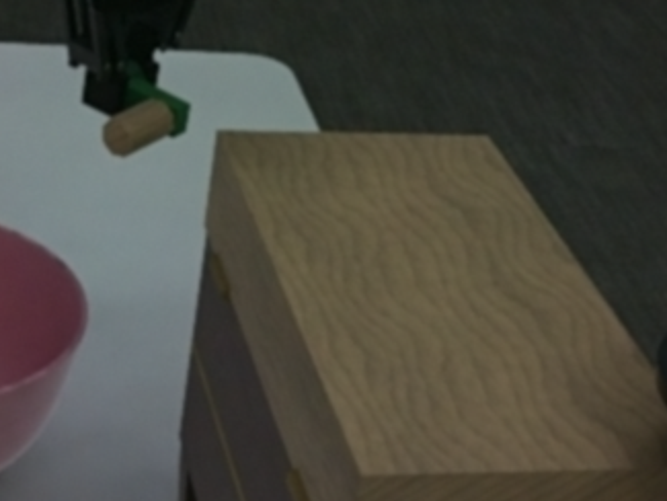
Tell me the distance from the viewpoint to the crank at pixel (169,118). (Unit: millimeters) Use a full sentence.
The crank at pixel (169,118) sits 722 mm from the camera.

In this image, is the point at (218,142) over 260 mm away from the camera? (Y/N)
Y

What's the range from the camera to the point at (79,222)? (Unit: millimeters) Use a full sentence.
The point at (79,222) sits 944 mm from the camera.

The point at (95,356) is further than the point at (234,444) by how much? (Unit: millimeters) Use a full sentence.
From the camera, the point at (95,356) is more distant than the point at (234,444) by 238 mm.

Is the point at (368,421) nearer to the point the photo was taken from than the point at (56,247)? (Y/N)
Y

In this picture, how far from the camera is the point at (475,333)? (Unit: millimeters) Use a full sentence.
The scene depth at the point at (475,333) is 528 mm.

